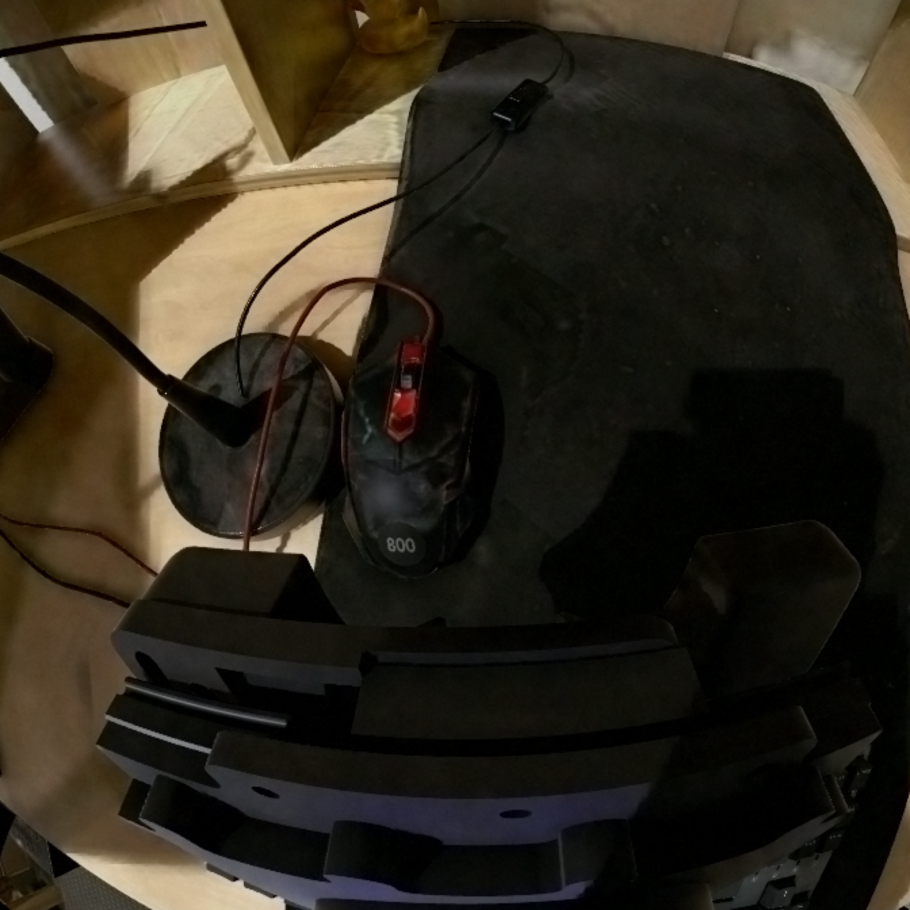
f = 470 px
Operator: How wide is the black computer mouse located at (412,401), so I know how far to open the claw?
A) 11 cm
B) 6 cm
Robot: B
Operator: Distance of the lamp cord switch from the lens?
A) 8 cm
B) 51 cm
C) 15 cm
D) 27 cm
Robot: D
Operator: The keyboard cable located at (83,591) is how far from the camera?
A) 6 cm
B) 11 cm
C) 42 cm
D) 22 cm
Robot: D
Operator: What is the longest dimension of the black computer mouse located at (412,401)?
A) 69 cm
B) 21 cm
C) 38 cm
D) 12 cm
Robot: D
